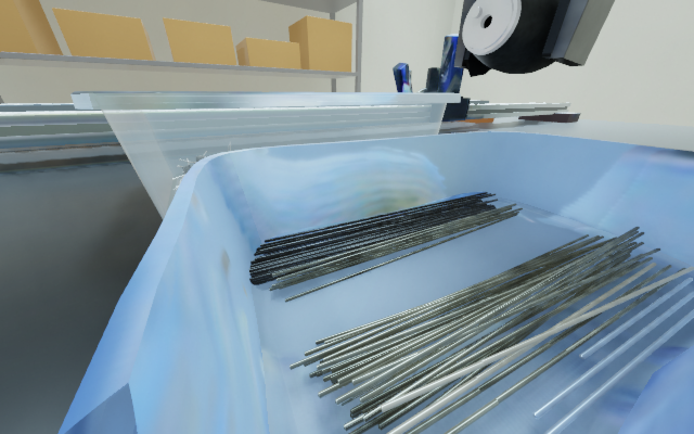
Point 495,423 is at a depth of 35 mm.
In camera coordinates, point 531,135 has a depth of 98 mm.
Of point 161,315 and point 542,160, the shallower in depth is point 161,315.
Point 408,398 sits 33 mm from the camera.
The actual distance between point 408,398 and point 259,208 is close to 56 mm.
